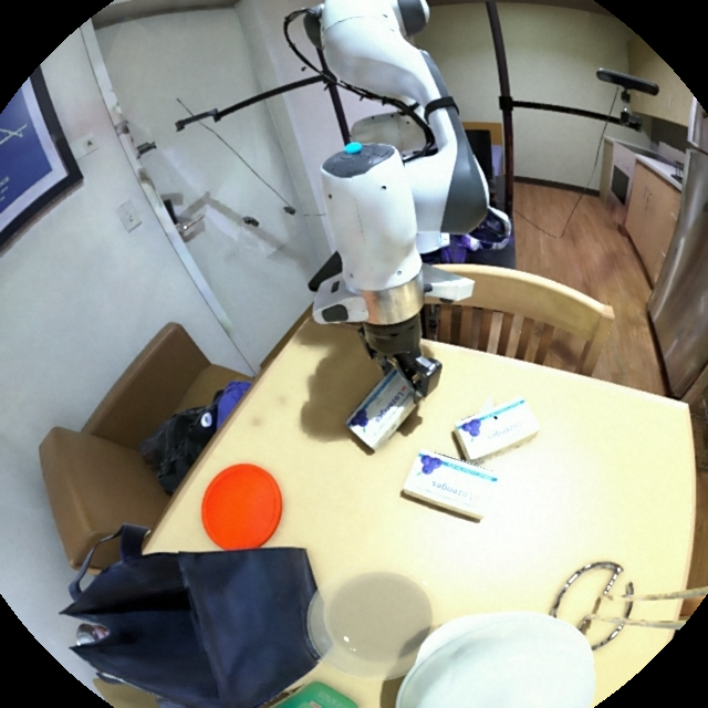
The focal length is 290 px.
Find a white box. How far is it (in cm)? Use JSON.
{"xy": [384, 407], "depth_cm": 44.3}
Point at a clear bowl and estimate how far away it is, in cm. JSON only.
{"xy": [368, 632], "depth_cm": 25.5}
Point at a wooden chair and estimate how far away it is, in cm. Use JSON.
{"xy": [514, 290], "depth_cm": 50.0}
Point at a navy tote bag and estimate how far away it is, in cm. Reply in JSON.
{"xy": [221, 630], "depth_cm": 13.9}
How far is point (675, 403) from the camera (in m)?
0.315
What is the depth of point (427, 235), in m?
0.739
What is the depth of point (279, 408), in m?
0.541
